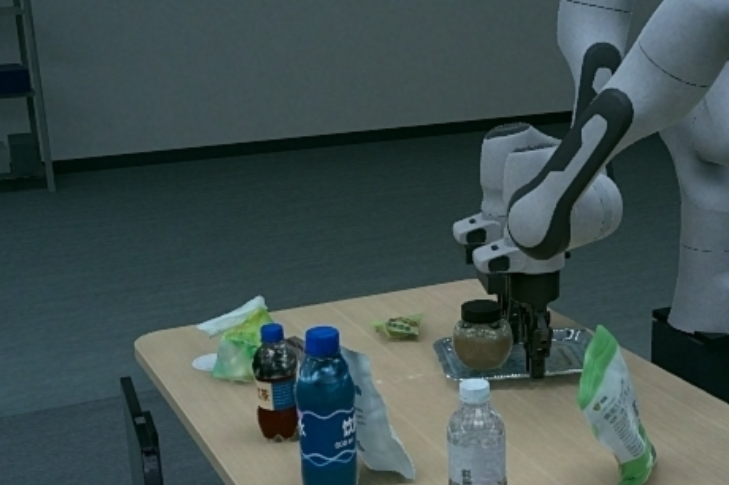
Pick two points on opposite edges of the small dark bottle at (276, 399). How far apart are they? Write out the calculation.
True span ≈ 12.7 cm
Edge pixels: (272, 342), (279, 435)
Apparent span = sqrt((279 - 272)^2 + (435 - 342)^2) = 93 px
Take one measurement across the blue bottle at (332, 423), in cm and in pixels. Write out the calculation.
True span ≈ 6.7 cm
Edge pixels: (298, 425), (354, 423)
Apparent span = sqrt((354 - 298)^2 + (425 - 423)^2) = 56 px
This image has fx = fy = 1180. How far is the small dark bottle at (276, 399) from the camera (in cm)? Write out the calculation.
Depth = focal length * true span / apparent span = 1180 * 12.7 / 93 = 161.1 cm
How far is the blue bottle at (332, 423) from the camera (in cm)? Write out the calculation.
Depth = focal length * true span / apparent span = 1180 * 6.7 / 56 = 141.2 cm
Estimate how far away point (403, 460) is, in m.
1.464
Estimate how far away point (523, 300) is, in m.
1.703
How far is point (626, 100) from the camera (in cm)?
144.8
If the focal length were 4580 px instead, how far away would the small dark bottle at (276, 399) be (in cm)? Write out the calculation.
Depth = focal length * true span / apparent span = 4580 * 12.7 / 93 = 625.4 cm
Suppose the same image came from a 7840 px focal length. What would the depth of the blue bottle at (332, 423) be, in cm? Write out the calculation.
Depth = focal length * true span / apparent span = 7840 * 6.7 / 56 = 938.0 cm
